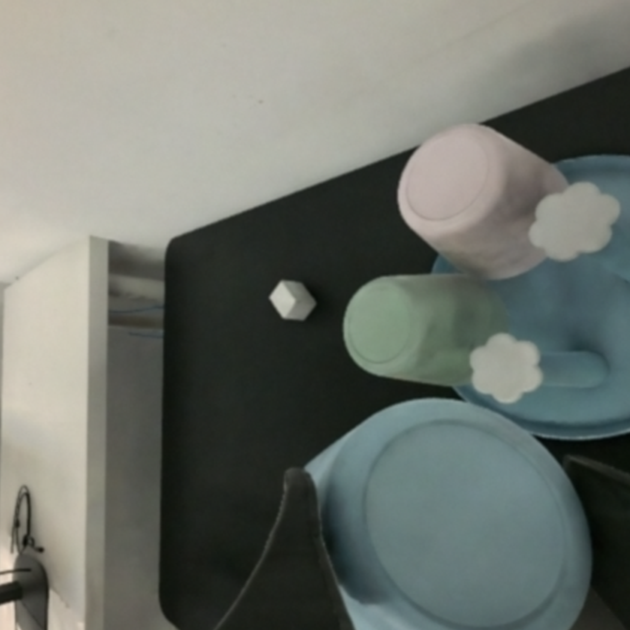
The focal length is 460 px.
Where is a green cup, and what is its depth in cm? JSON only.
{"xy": [431, 320], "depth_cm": 24.4}
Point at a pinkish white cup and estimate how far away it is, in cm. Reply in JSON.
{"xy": [484, 169], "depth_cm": 22.0}
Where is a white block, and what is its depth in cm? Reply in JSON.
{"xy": [286, 298], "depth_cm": 47.2}
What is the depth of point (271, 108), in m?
0.352
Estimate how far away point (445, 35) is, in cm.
26.9
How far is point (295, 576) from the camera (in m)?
0.068
